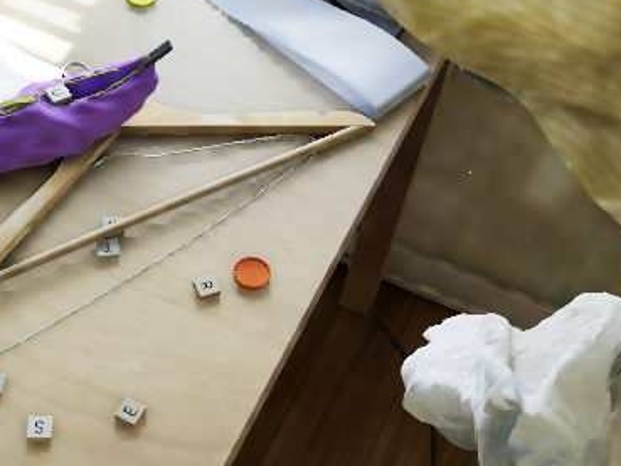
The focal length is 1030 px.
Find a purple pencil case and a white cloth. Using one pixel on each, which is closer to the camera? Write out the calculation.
Purple pencil case: pixel (105, 105), depth ≈ 93.9 cm
White cloth: pixel (554, 381), depth ≈ 57.7 cm
Comparison: 57.7 < 93.9
Closer: white cloth
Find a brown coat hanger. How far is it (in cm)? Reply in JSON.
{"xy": [355, 123], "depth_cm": 99.1}
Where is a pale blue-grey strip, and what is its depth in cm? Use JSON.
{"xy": [360, 59], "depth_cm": 101.6}
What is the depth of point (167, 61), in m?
1.040
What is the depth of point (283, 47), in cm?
105.6
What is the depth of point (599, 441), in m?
0.593
